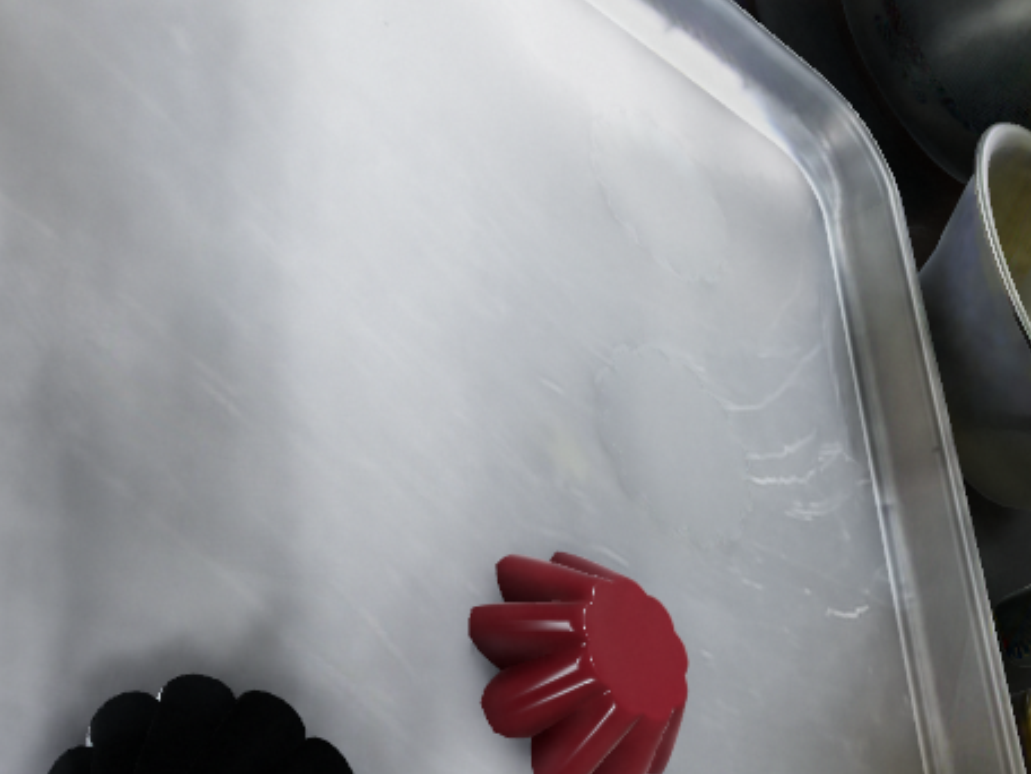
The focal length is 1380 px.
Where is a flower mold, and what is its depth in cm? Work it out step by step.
Position in the image: (607, 686)
Edge pixels: (486, 657), (684, 707)
Span in pixels = sqrt((684 - 486)**2 + (707 - 657)**2) = 204 px
Actual span ~ 4.8 cm
Depth = focal length * actual span / span in pixels = 1380 * 4.8 / 204 = 32.5 cm
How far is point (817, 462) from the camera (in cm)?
45.9
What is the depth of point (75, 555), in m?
0.253
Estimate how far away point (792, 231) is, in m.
0.513
